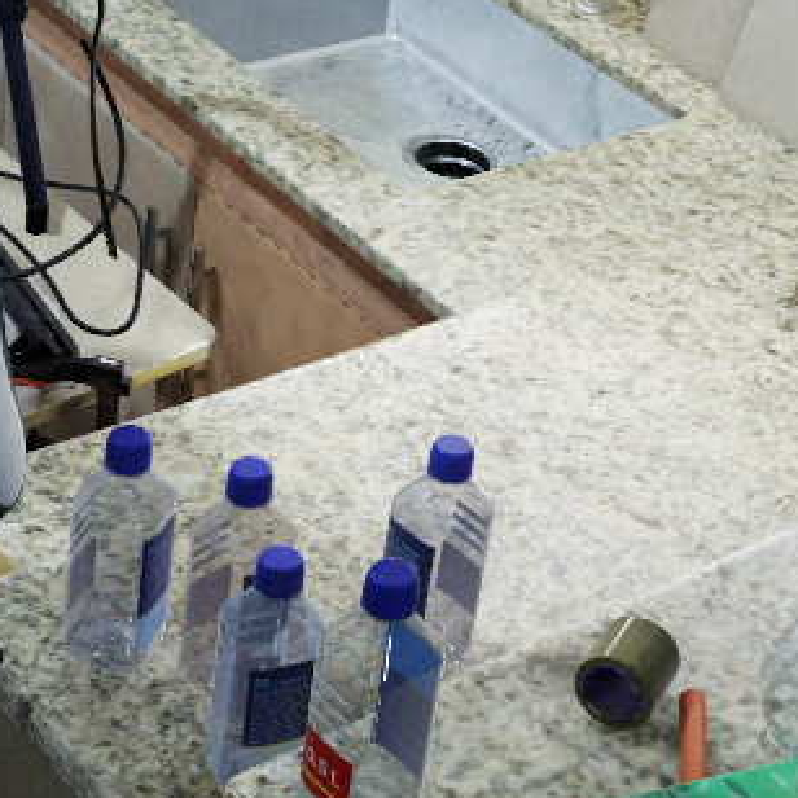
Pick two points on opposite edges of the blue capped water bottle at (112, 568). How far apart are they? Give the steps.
Actual size ≈ 7.0 cm
Edges: (67, 565), (170, 574)
Apparent size = sqrt((170 - 67)^2 + (574 - 565)^2) = 103 px
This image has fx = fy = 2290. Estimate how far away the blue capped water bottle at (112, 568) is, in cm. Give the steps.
Distance = focal length * actual size / apparent size = 2290 * 7.0 / 103 = 155.6 cm
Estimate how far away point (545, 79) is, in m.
2.649
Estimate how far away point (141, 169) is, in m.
2.473
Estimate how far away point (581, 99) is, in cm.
260.8
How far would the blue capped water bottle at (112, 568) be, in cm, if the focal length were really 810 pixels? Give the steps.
Distance = focal length * actual size / apparent size = 810 * 7.0 / 103 = 55.0 cm
